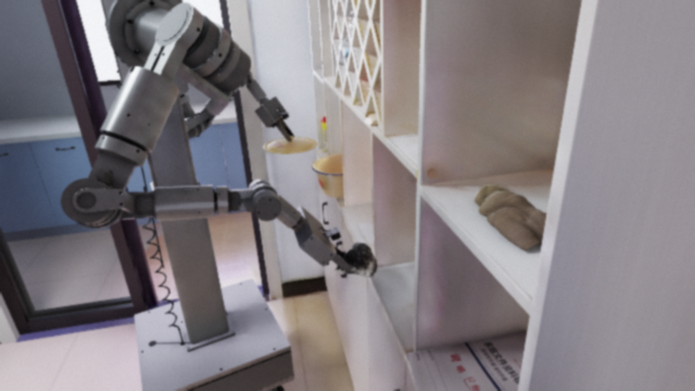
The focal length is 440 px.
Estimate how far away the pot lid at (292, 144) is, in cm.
189.5
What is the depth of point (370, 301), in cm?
130.3
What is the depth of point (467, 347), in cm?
96.1
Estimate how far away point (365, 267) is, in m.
1.13
